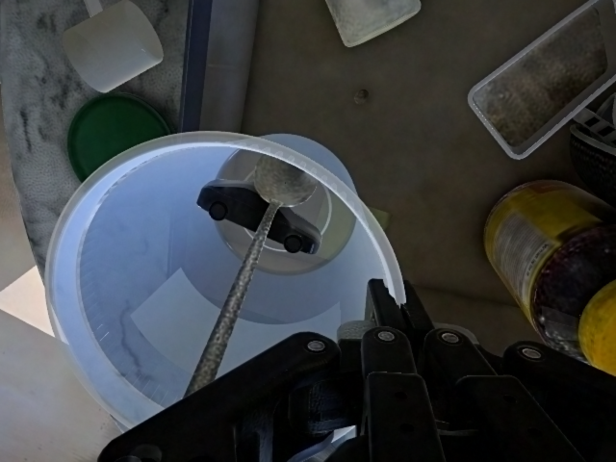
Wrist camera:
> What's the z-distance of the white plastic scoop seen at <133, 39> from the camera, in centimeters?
31.1 cm
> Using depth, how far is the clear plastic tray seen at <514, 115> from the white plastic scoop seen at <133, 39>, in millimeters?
258 mm
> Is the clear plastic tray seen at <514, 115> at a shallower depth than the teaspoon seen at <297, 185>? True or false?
false
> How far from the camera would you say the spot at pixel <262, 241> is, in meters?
0.222 m
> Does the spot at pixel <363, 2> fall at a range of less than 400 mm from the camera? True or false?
true
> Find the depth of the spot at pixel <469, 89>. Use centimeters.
33.3 cm
